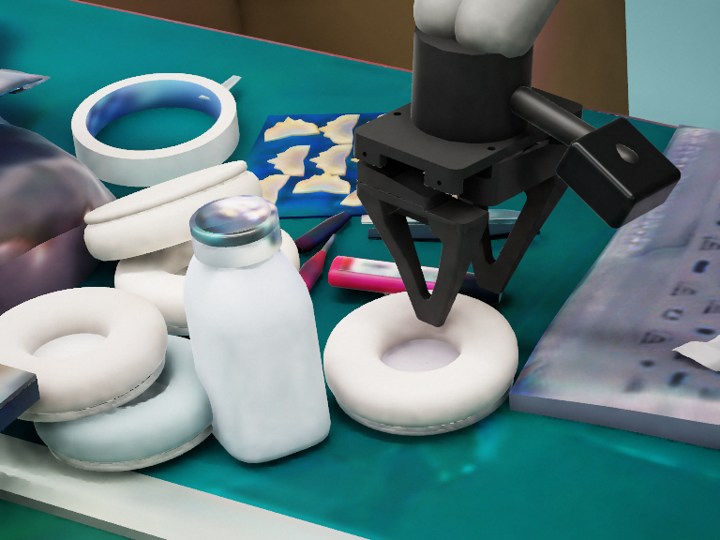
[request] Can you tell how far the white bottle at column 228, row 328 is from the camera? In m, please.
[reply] 1.4
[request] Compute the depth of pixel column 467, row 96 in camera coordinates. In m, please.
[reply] 1.4
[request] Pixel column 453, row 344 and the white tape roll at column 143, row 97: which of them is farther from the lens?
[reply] white tape roll at column 143, row 97
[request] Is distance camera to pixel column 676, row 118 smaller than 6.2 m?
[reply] yes
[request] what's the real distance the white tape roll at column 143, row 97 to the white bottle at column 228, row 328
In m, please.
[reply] 0.3
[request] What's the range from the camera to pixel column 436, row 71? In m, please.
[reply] 1.4
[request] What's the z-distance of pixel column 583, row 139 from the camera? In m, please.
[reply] 1.3
